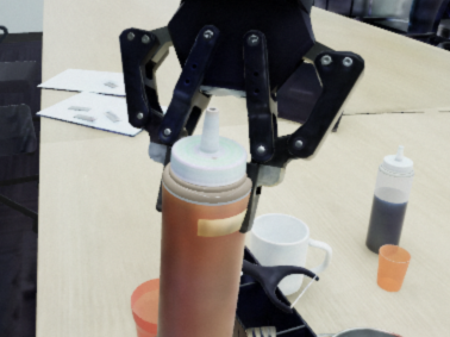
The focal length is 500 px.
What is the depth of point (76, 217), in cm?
86.4
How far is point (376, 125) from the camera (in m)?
1.236
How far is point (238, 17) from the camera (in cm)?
26.9
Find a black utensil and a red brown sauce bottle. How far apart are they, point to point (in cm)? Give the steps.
Black utensil: pixel (268, 274), depth ≈ 53.3 cm
Red brown sauce bottle: pixel (189, 282), depth ≈ 26.8 cm
Difference in the image plane ≈ 12.3 cm
Depth difference = 53.3 - 26.8 = 26.5 cm
Distance = √(difference in the image plane² + depth difference²) = √(12.3² + 26.5²) = 29.2 cm
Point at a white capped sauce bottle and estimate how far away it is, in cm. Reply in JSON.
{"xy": [392, 182], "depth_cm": 70.9}
